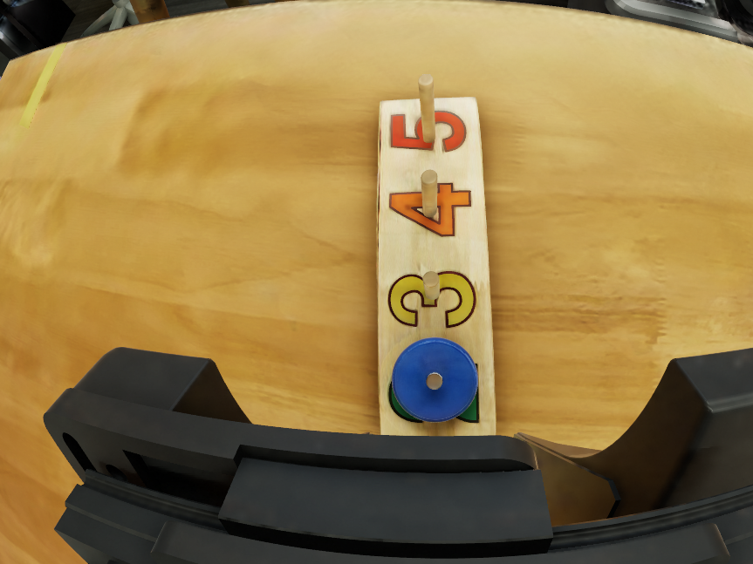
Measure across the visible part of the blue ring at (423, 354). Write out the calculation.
Real size ~ 3.8 cm
Edges: (391, 380), (478, 380)
Apparent size = 478 - 391 = 87 px
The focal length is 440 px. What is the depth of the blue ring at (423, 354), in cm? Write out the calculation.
Distance = focal length * real size / apparent size = 440 * 3.8 / 87 = 19.2 cm
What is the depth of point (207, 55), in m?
0.271
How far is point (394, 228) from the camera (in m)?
0.216
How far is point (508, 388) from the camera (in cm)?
20.3
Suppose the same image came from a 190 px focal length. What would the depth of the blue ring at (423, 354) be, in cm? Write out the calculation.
Distance = focal length * real size / apparent size = 190 * 3.8 / 87 = 8.3 cm
